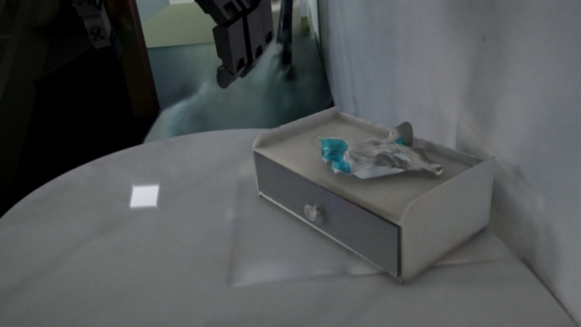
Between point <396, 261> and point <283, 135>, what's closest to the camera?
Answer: Point <396, 261> is closer.
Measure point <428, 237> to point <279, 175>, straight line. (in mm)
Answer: Roughly 192 mm.
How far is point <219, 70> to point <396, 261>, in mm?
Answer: Approximately 291 mm.
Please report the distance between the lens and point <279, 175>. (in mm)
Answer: Roughly 584 mm from the viewpoint.
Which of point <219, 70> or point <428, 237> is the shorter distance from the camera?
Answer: Point <428, 237>.
